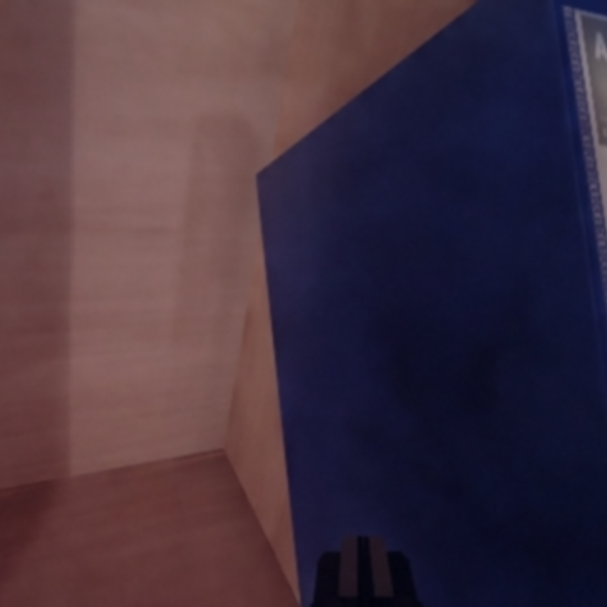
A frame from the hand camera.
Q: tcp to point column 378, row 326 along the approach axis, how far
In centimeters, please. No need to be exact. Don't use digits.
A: nine centimetres
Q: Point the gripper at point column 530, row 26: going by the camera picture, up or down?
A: up
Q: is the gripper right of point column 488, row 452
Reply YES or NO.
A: NO
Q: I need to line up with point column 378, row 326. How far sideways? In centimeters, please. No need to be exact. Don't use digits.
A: right one centimetre
